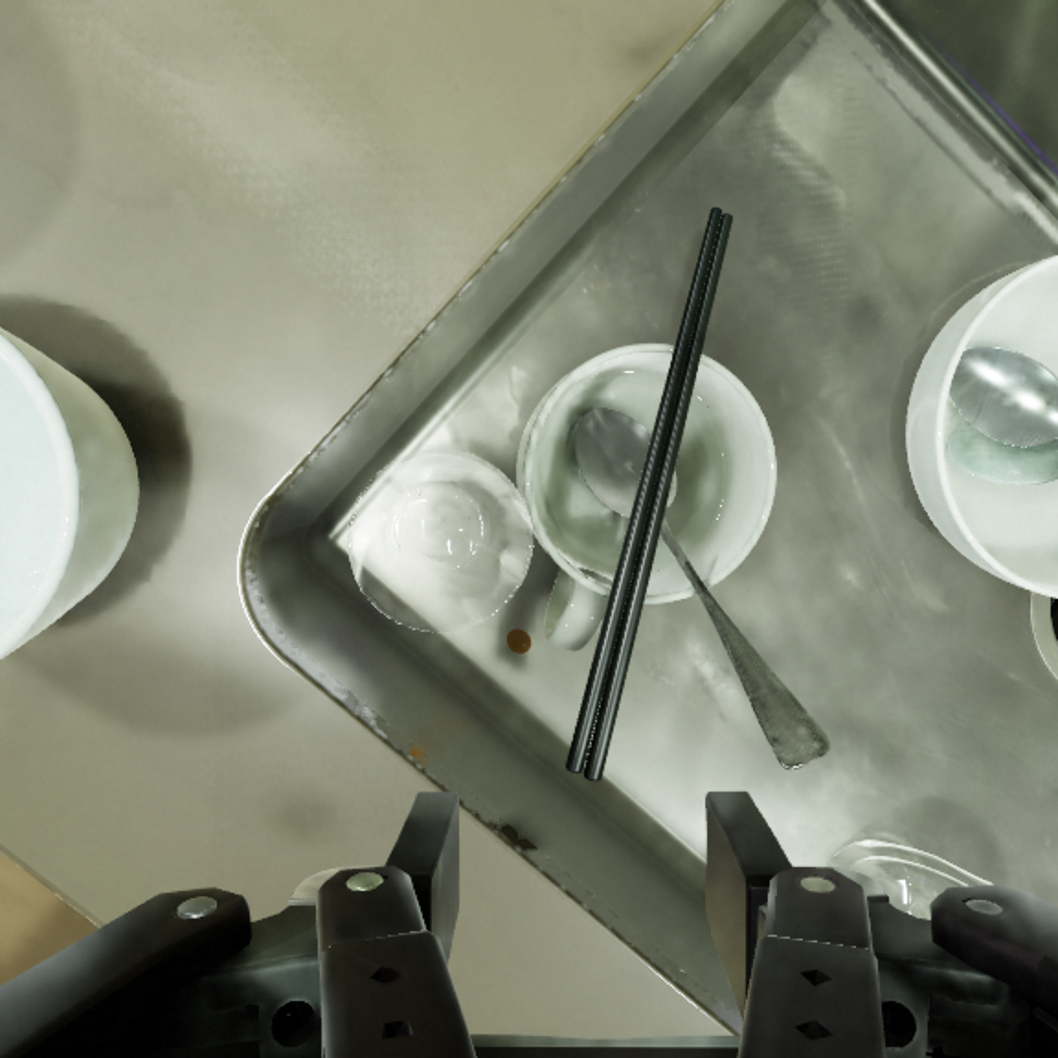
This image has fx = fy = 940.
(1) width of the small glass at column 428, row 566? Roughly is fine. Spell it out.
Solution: Three inches
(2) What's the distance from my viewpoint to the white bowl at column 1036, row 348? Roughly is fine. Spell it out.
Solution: Eighteen inches
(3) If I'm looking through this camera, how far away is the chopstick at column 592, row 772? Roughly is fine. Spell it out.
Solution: Sixteen inches
